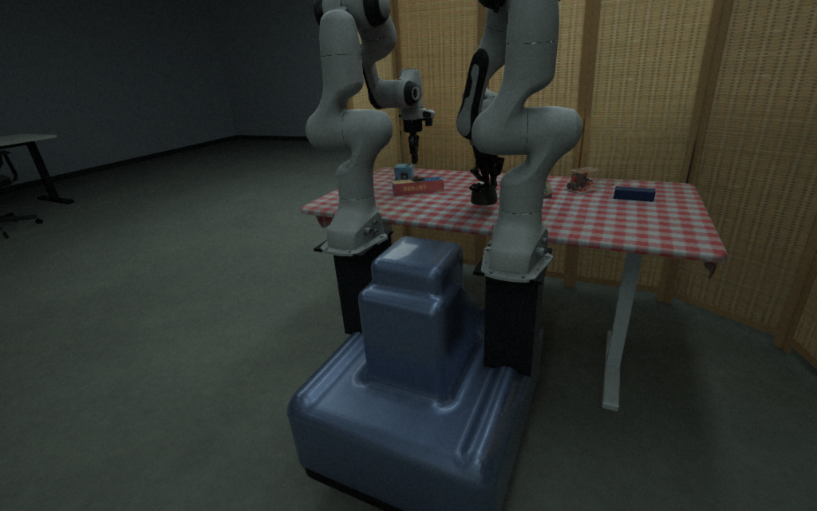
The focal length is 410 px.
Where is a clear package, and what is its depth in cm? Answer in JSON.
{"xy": [578, 180], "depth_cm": 159.9}
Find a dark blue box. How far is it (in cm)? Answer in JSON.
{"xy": [619, 194], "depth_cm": 150.7}
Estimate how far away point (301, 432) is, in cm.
117.4
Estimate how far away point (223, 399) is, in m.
1.709
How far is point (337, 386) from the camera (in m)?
1.219
